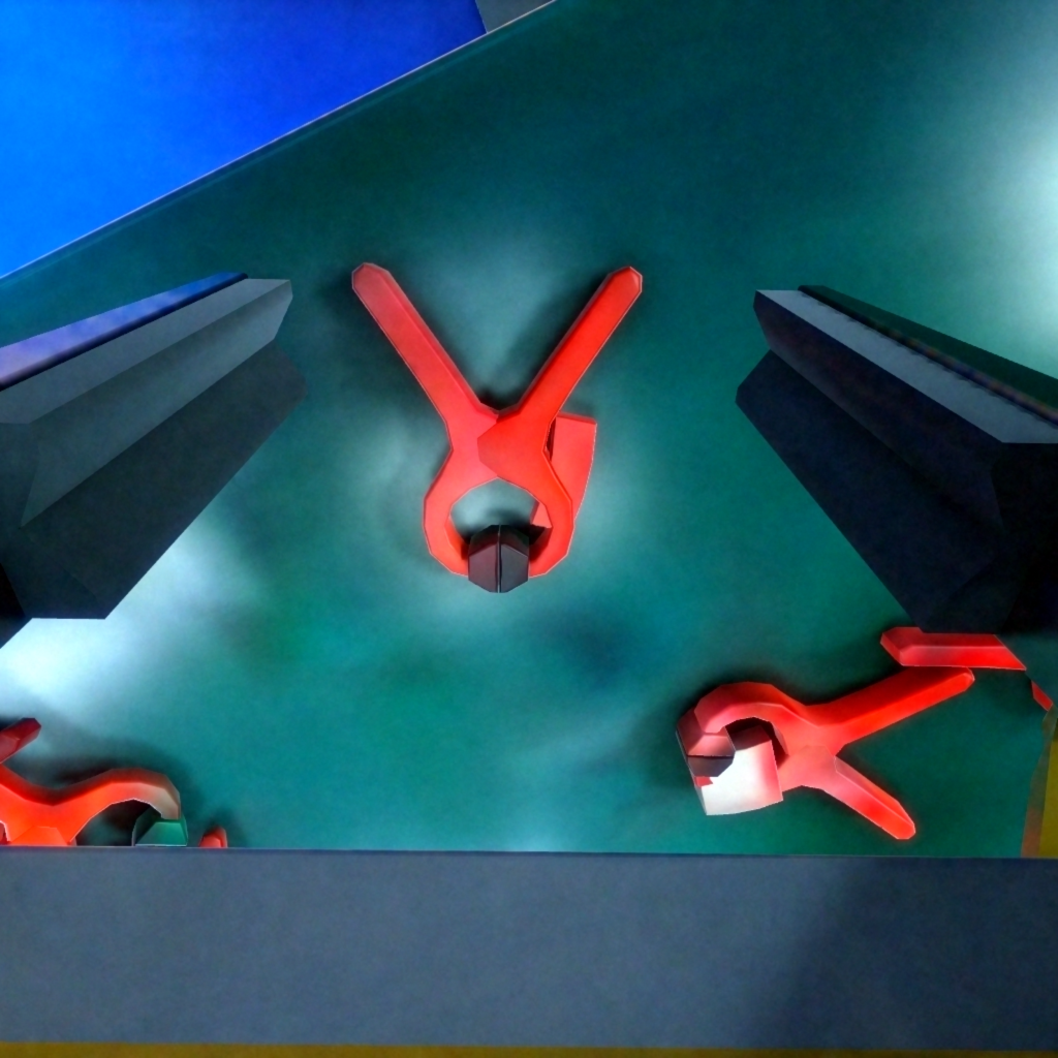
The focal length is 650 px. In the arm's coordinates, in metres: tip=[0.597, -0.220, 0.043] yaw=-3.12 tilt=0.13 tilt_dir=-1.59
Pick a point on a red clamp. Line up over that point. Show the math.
Red clamp: at (543, 474)
Spot straight below the gripper: (523, 309)
Gap right in the image: about 0.006 m
Gap up in the image: about -0.041 m
Image right, in the arm's axes = (cos(yaw), sin(yaw)) = (cos(-3.12), sin(-3.12)) = (-1.000, -0.022)
Image up, in the arm's axes = (-sin(yaw), cos(yaw)) = (0.022, -1.000)
Move = gap right * image right + gap up * image up = 0.006 * (-1.000, -0.022) + (-0.041) * (0.022, -1.000) = (-0.007, 0.041) m
Goal = tip + move = (0.597, -0.220) + (-0.007, 0.041) = (0.590, -0.179) m
Distance to move = sqrt((-0.007)^2 + 0.041^2) = 0.042 m
Lined up to begin with (within 0.02 m)? 0.042 >= 0.02, so no
